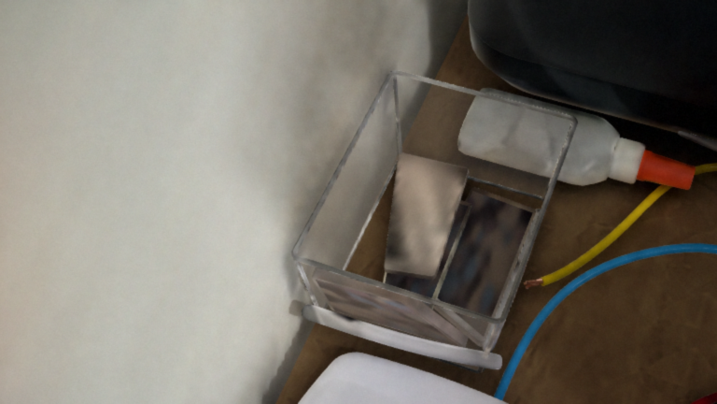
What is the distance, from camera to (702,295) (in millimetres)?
440

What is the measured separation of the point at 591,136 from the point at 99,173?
283 millimetres

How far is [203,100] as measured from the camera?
0.290m

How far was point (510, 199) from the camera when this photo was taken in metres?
0.476

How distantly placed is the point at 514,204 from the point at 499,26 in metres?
0.081

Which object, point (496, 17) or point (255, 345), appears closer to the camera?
point (255, 345)

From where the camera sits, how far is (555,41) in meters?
0.456

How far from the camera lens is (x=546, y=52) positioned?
0.463 meters

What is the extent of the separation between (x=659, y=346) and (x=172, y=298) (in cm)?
21.8

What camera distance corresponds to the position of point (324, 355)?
0.426 meters

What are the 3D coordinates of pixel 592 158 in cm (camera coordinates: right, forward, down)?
(10.6, 46.4, -2.0)

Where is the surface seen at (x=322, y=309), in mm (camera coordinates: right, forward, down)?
(-15, 412, 43)

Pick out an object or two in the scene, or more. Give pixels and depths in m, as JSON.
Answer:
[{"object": "dark flat rectangle", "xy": [501, 223], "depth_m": 0.457}, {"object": "yellow wire", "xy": [552, 277], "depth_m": 0.440}, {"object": "blue wire", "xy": [580, 281], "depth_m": 0.435}, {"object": "clear box", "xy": [538, 138], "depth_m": 0.451}]

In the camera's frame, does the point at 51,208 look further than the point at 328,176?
No

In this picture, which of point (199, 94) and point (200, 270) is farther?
point (200, 270)

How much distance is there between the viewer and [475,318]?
0.376m

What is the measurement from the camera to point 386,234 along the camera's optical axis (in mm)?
465

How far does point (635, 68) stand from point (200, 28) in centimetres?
24.1
